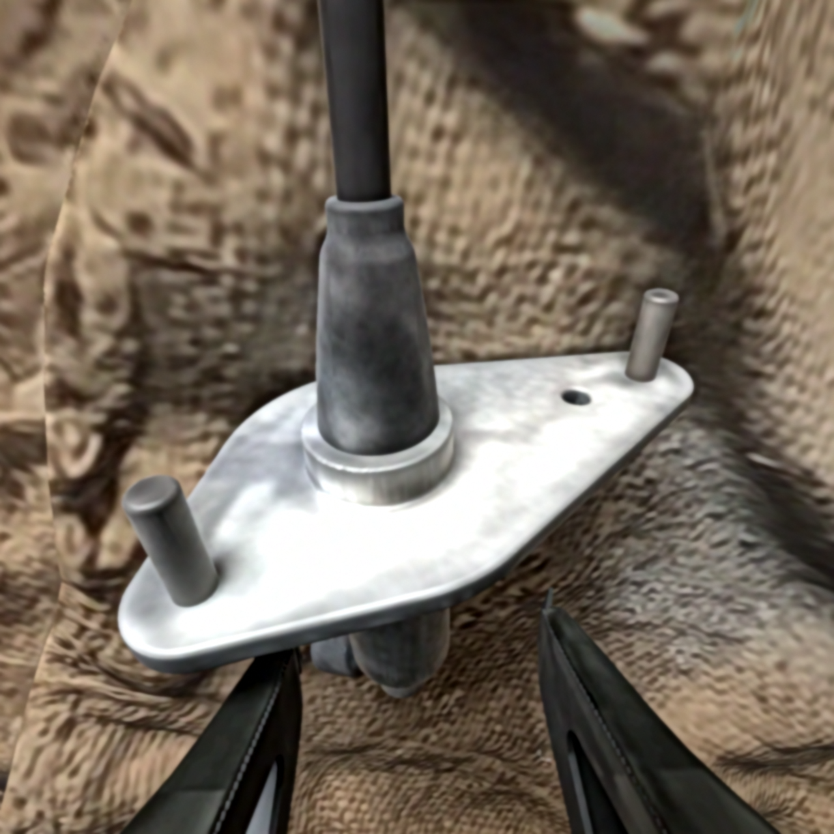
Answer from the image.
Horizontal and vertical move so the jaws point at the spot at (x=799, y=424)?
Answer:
Right: 9.3 cm and up: 2.1 cm.
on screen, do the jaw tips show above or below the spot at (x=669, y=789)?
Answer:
Above.
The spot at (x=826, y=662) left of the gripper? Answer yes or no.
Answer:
No.
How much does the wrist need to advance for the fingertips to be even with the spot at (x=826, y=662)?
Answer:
3.8 cm.
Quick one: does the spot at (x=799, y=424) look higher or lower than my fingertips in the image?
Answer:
Higher.
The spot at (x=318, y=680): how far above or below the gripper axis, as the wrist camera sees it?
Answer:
Down: 8.4 cm.
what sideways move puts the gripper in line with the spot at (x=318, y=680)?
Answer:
Left: 3.4 cm.
